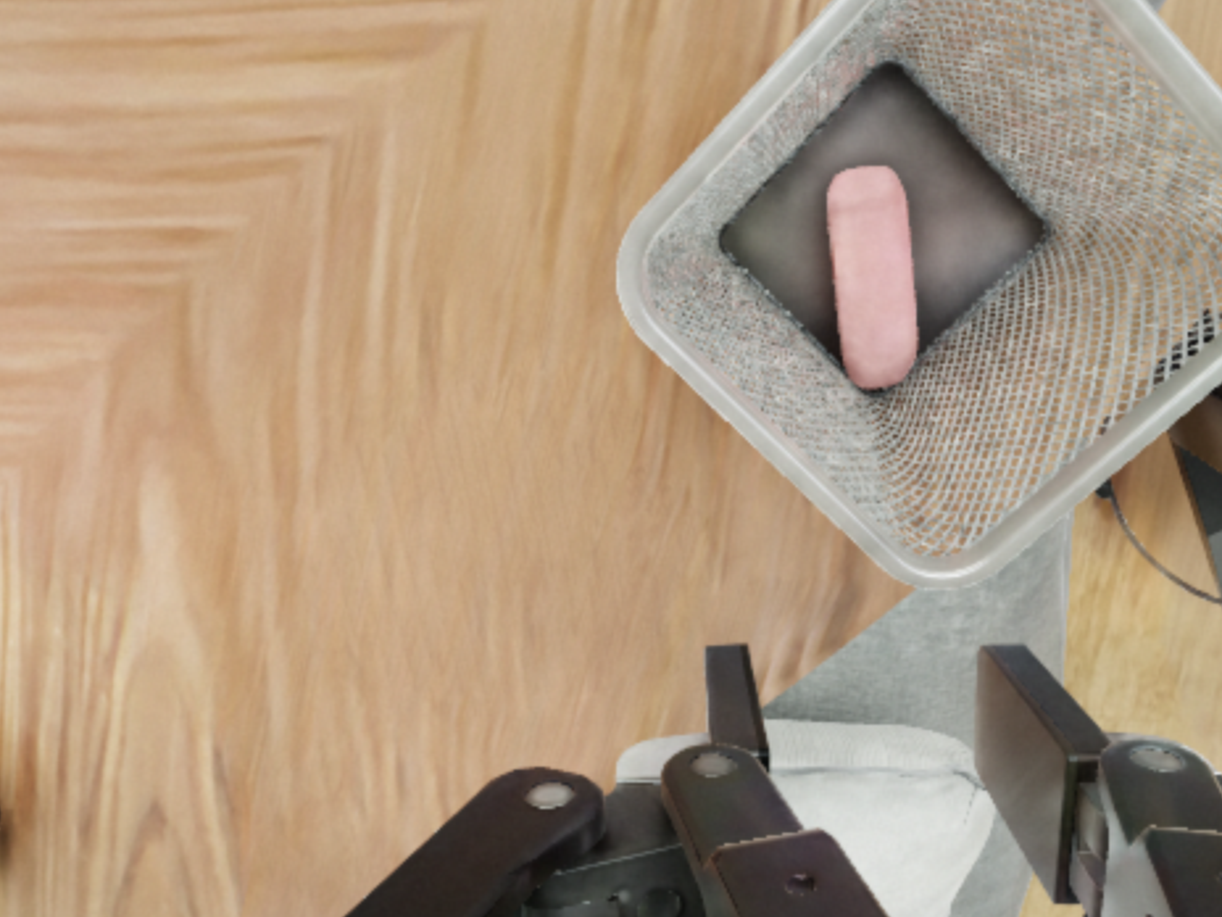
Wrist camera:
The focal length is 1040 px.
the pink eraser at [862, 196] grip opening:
2.1 centimeters
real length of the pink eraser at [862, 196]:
5.9 centimeters
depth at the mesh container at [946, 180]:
28.4 centimeters
